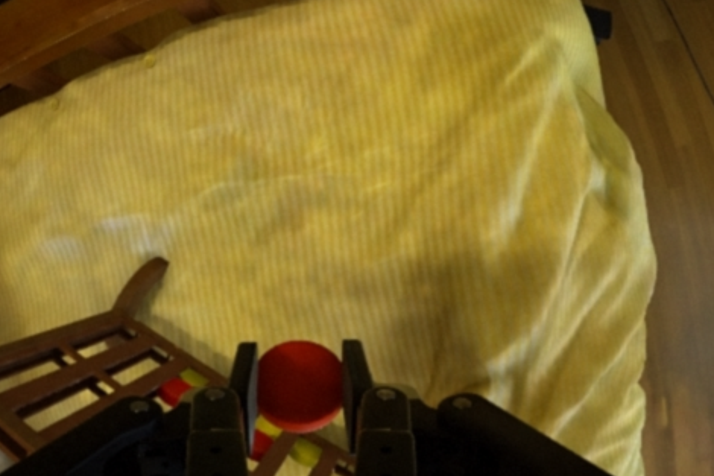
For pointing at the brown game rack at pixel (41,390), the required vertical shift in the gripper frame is down.
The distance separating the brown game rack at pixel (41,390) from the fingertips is 195 millimeters.
